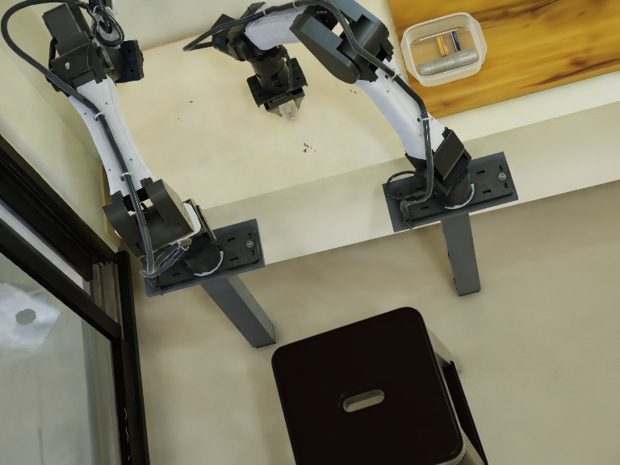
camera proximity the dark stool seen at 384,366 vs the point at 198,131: The dark stool seen at 384,366.
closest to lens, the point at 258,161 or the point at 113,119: The point at 113,119.
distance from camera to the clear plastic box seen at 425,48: 1.9 meters.
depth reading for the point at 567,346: 2.0 meters.
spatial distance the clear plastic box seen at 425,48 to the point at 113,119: 0.7 meters.
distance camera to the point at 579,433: 2.0 meters.
